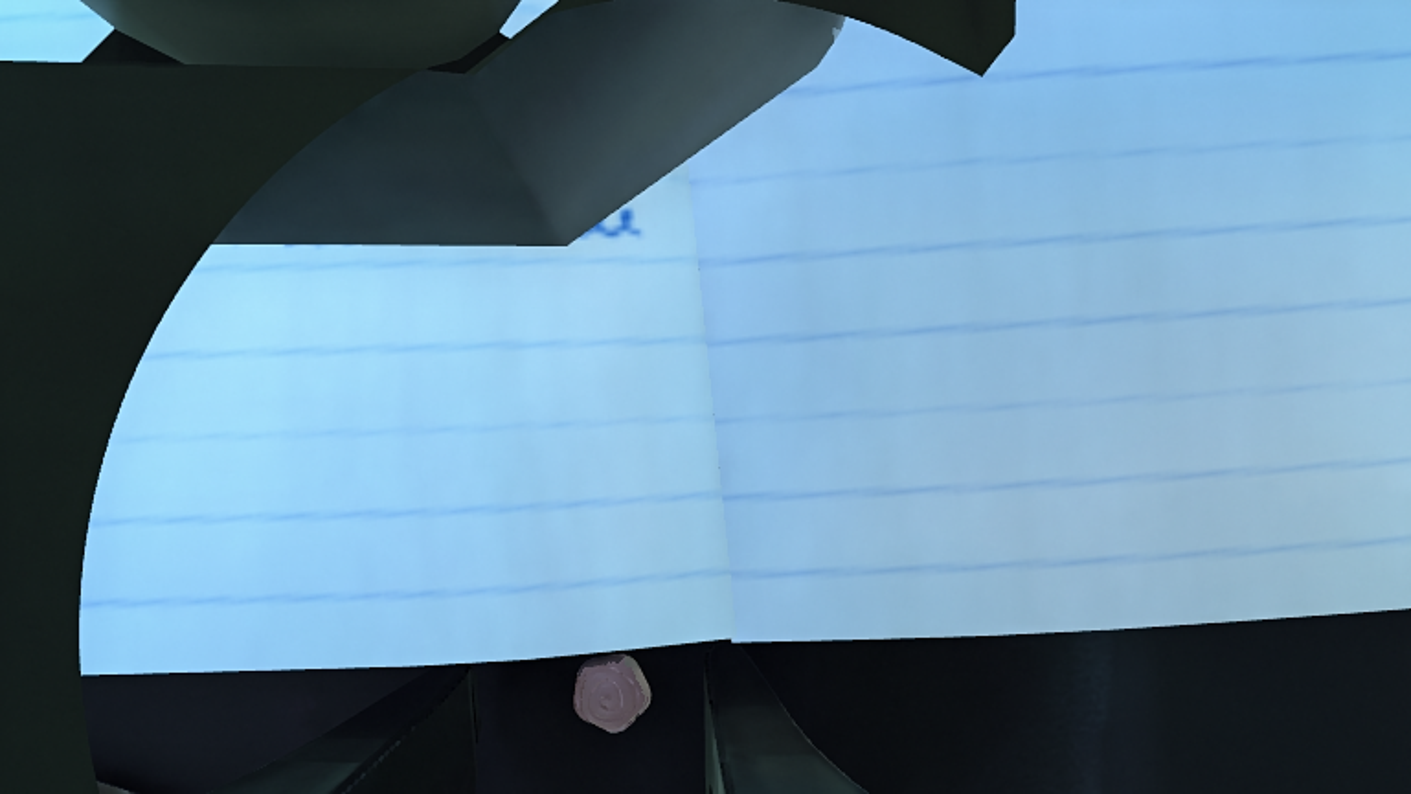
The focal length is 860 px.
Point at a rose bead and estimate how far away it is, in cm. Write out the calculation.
Location: (612, 704)
Endpoints: (611, 654), (611, 733)
Size in pixels = 733 - 654 = 79 px
True size: about 1.0 cm
Distance from the camera = focal length * true size / size in pixels = 860 * 1.0 / 79 = 10.9 cm
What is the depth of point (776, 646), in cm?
12.1
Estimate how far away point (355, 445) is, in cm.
7.6
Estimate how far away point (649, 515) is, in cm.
8.1
